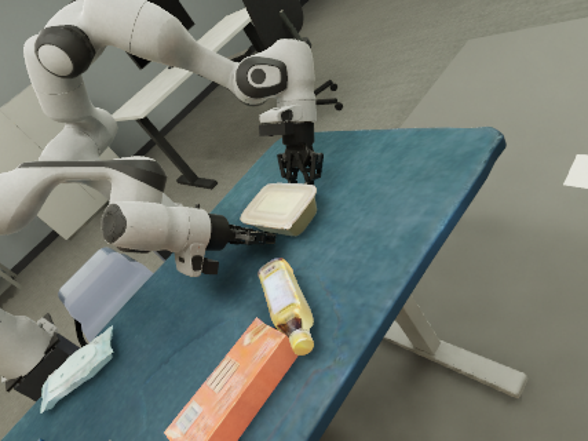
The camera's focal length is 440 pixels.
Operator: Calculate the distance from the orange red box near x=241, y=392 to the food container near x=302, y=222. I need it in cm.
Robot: 38.7 cm
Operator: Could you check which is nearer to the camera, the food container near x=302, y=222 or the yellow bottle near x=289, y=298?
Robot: The yellow bottle
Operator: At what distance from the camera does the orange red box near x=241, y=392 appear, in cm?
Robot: 65.5 cm
